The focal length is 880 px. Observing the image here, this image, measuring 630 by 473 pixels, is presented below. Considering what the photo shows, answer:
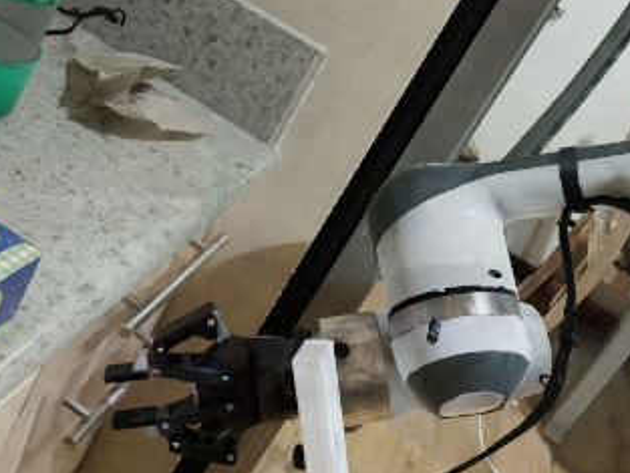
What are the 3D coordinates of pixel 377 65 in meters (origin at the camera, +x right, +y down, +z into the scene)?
(0.054, -0.152, 0.779)

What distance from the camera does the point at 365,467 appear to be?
1.973 metres

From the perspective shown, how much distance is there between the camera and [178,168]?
0.678 metres

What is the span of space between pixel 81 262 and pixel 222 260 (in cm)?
37.3

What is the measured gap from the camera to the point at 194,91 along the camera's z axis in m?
0.810

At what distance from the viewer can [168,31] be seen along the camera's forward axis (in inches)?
31.40

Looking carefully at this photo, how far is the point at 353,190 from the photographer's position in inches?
34.44

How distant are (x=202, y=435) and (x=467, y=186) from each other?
31.2 cm

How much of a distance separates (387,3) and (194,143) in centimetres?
20.8

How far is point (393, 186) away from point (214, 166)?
147 mm

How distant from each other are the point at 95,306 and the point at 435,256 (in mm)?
258

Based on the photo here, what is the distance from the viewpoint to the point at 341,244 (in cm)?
90.4

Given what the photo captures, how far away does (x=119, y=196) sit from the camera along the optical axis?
59.8cm

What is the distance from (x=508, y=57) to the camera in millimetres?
794

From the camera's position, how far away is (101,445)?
999 mm

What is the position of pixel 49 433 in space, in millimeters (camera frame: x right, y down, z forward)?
(-227, 167, 751)

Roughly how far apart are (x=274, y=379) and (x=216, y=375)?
0.049 metres

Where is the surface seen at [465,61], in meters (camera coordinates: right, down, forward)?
(0.135, -0.159, 0.805)
